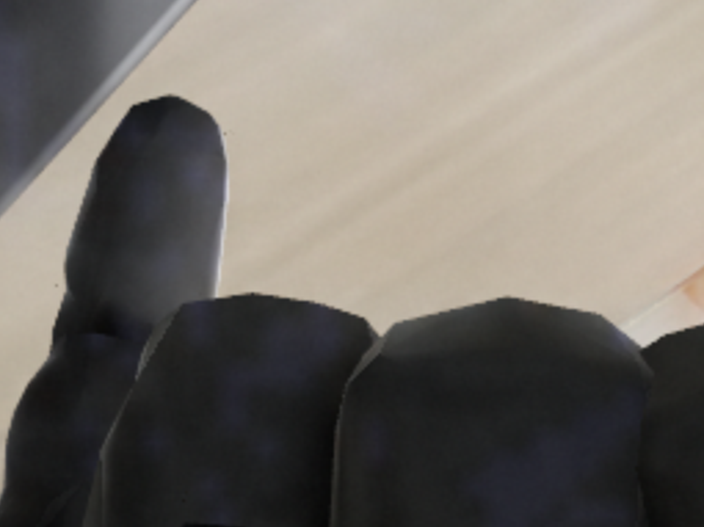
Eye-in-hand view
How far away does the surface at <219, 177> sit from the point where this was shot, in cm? About 12.9 centimetres
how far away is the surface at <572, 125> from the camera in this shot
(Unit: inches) About 11.8 inches
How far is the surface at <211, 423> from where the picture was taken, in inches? About 2.4 inches
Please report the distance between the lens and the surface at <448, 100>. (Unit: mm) About 257 millimetres
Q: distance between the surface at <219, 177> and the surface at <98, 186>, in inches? About 0.6 inches
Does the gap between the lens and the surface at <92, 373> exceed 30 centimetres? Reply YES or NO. NO
